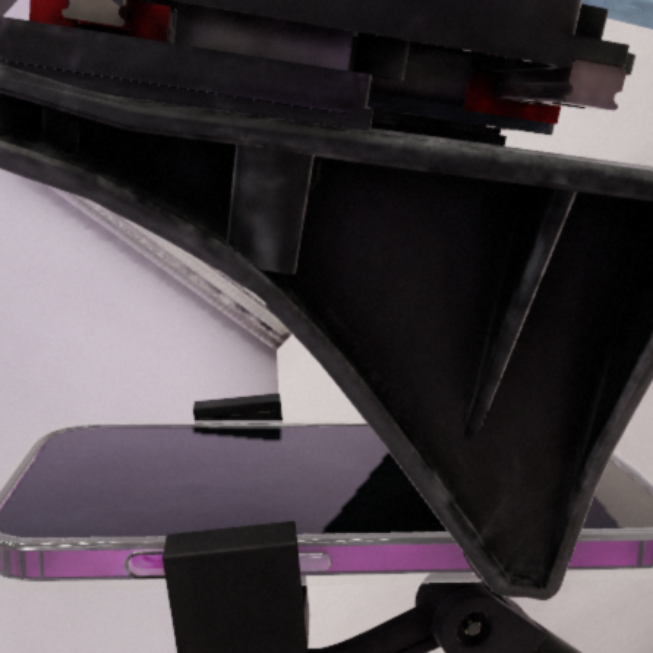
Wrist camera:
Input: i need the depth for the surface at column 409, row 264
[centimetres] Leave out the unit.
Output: 13.0
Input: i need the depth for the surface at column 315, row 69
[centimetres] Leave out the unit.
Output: 10.2
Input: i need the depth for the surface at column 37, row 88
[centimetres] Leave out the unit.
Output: 10.1
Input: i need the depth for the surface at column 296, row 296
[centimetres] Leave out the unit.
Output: 12.3
